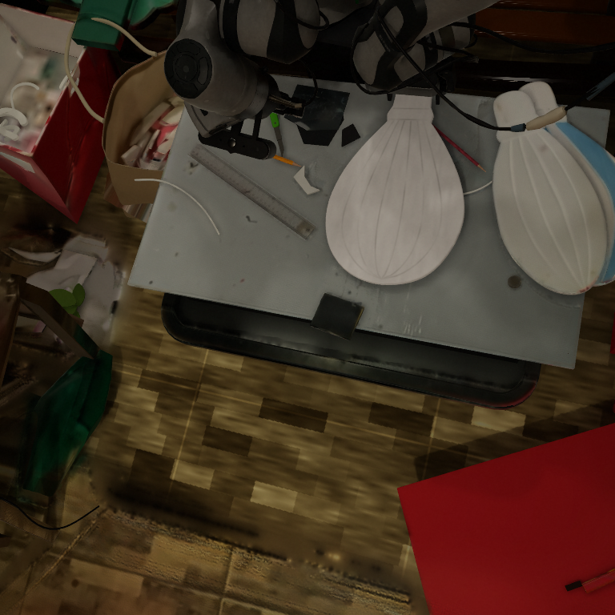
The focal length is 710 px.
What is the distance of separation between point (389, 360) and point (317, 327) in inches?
5.78

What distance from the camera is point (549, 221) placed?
1202mm

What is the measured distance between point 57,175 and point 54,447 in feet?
2.21

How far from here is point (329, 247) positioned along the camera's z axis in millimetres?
1278

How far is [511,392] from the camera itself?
1.19m

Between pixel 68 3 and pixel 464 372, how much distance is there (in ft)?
4.28

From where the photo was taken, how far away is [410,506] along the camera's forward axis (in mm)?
1482

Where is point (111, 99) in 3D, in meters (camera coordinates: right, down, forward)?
(-0.451, -0.479, 1.628)

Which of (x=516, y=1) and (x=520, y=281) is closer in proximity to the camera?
(x=520, y=281)

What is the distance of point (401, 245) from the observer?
1240 millimetres

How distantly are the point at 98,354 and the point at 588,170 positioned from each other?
4.058ft

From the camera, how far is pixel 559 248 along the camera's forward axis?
1.19 meters

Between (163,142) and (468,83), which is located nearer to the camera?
(468,83)

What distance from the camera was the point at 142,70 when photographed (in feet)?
5.41

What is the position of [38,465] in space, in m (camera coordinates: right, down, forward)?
(-0.674, 0.395, 1.767)

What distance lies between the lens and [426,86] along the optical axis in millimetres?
1131

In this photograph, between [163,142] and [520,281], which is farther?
[163,142]
